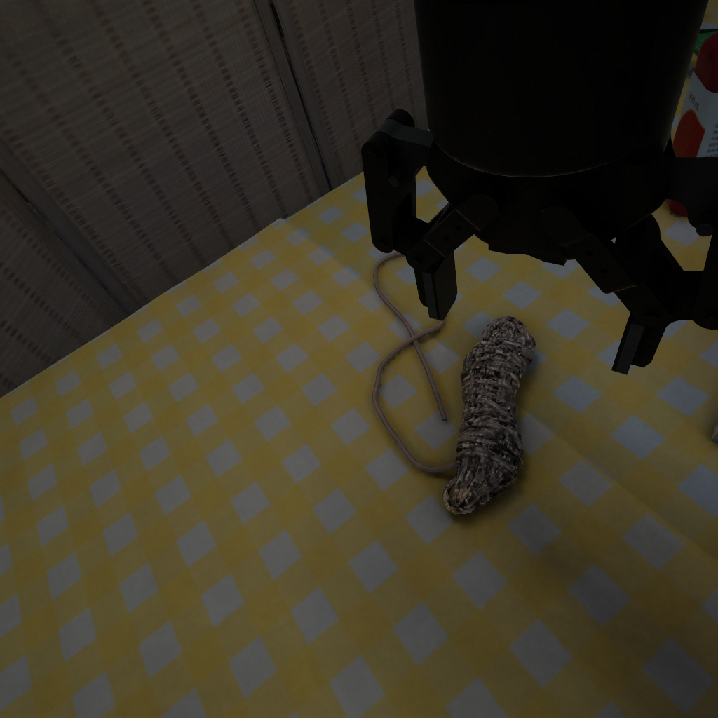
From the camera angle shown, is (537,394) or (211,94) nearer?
(537,394)

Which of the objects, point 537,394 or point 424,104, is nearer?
point 537,394

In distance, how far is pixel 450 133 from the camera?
0.146 m

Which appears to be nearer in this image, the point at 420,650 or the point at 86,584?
the point at 420,650

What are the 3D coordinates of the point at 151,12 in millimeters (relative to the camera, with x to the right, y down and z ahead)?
(-305, -509, 721)

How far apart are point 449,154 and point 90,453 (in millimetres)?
492

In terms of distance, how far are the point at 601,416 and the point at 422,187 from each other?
382mm

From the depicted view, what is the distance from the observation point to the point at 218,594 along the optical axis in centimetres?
38.8

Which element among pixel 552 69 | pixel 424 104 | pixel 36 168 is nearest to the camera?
pixel 552 69

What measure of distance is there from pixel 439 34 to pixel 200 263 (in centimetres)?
93.5

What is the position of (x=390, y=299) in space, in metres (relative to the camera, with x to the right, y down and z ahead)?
(0.035, -0.066, 0.536)

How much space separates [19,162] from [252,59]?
0.405 meters

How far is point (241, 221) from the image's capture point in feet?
3.261

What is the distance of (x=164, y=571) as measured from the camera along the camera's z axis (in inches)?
16.13

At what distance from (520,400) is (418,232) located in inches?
9.57

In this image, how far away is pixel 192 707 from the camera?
345 mm

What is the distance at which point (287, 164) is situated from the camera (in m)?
0.985

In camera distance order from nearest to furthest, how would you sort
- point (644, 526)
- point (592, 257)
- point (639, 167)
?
1. point (639, 167)
2. point (592, 257)
3. point (644, 526)

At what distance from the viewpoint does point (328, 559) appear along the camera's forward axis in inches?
15.11

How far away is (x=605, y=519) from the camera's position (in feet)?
1.163

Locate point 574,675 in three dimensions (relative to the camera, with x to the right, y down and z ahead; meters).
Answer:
(0.134, 0.197, 0.306)

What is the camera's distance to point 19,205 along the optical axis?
0.742 m

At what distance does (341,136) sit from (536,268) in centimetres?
68.4
